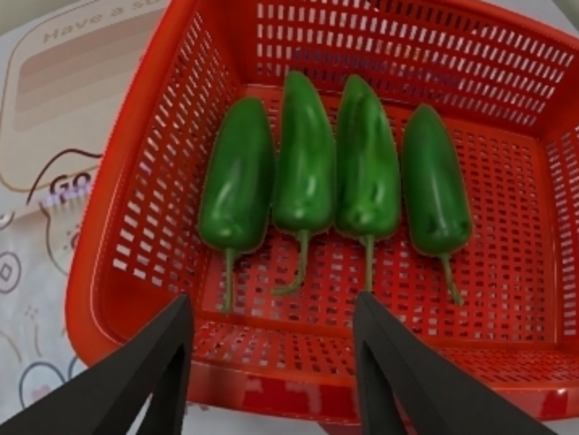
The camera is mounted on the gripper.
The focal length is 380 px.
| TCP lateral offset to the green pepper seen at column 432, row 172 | Right by 98 millimeters. |
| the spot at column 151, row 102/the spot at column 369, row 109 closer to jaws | The spot at column 151, row 102. |
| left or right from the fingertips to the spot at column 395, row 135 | Right. |
